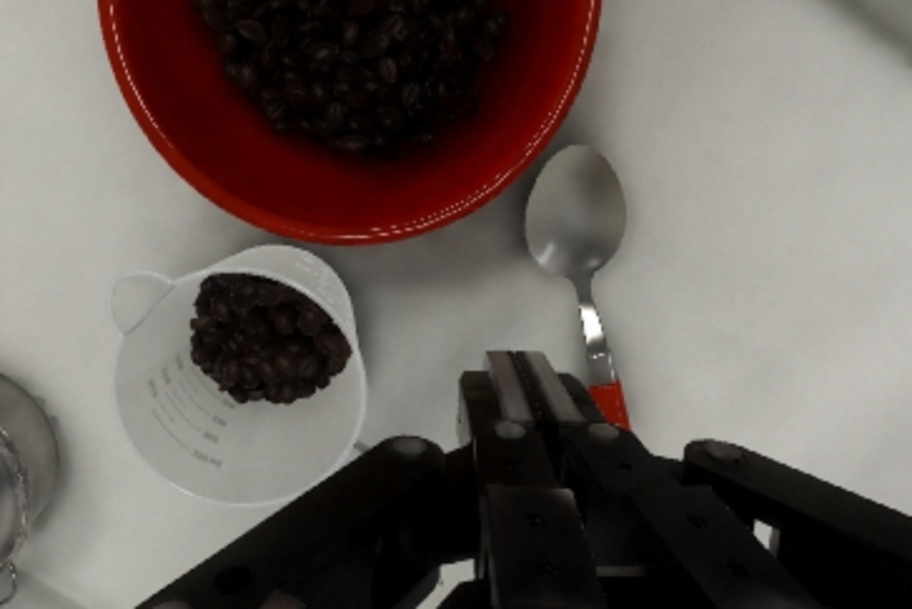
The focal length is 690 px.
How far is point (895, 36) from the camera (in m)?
0.267
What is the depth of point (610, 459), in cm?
11.4
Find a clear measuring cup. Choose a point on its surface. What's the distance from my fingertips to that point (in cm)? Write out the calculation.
Where the fingertips would meet: at (509, 391), depth ≈ 16.6 cm
Clear measuring cup: at (204, 379), depth ≈ 28.4 cm
Forward = object depth - fingertip depth = 28.4 - 16.6 = 11.8 cm
Right of the fingertips ≈ -10.3 cm
Down from the fingertips ≈ 1.8 cm
Total distance = √(forward² + right² + down²) = √(11.8² + (-10.3)² + 1.8²) = 15.8 cm
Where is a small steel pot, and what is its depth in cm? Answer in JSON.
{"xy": [33, 439], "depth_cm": 29.7}
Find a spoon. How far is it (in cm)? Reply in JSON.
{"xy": [557, 211], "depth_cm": 28.2}
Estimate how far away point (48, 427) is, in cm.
31.0
